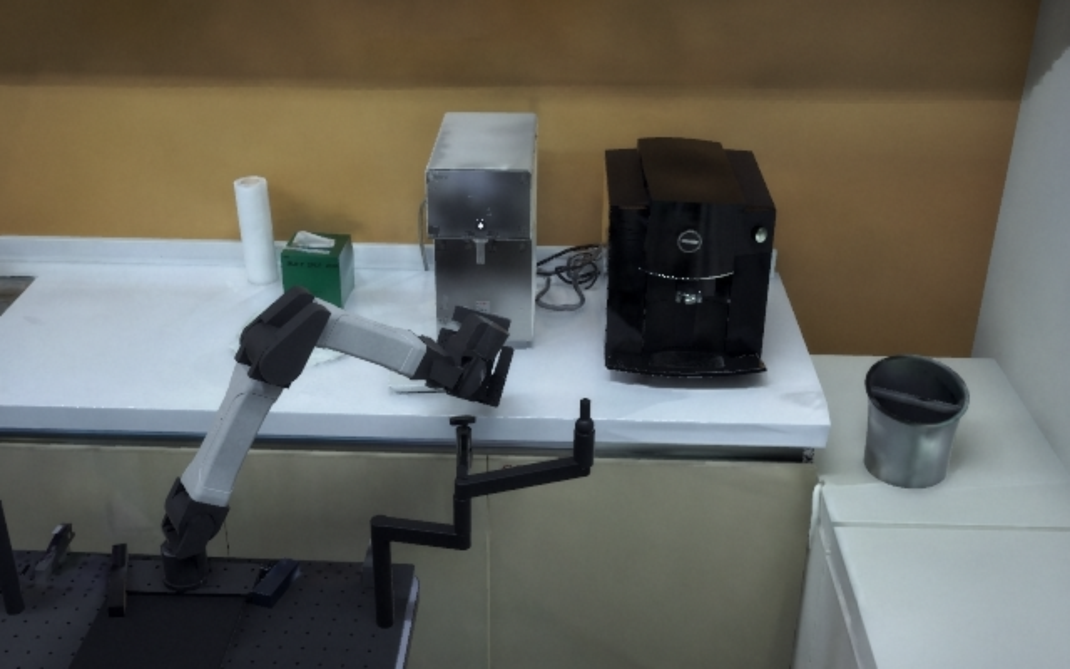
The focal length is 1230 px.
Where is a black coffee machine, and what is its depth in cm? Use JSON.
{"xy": [657, 313], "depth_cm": 218.8}
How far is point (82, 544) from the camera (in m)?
2.252
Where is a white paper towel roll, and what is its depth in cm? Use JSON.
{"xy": [246, 189], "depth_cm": 244.1}
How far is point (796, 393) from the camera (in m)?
2.168
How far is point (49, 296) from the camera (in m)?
2.480
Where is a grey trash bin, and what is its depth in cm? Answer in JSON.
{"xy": [906, 385], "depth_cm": 220.3}
